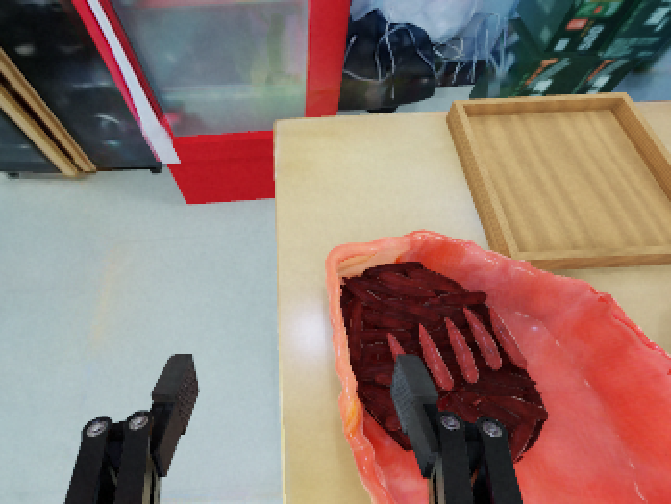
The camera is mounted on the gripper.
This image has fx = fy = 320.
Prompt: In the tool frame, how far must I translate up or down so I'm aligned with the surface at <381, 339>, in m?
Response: 0.083 down

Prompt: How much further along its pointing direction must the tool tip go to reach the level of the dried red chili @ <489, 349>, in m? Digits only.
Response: 0.105

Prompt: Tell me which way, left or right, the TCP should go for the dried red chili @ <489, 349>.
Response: right

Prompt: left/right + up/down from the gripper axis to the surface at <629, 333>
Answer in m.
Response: 0.243 right, 0.062 down

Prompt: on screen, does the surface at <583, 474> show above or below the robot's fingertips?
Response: Below.

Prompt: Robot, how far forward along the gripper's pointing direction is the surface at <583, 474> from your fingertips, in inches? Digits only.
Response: 2.2

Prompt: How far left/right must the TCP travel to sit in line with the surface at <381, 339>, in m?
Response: 0.070 right

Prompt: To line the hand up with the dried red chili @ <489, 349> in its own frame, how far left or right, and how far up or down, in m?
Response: 0.148 right, 0.079 down

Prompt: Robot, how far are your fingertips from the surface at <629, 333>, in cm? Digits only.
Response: 27.1

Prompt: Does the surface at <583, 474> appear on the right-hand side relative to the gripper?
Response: Yes.

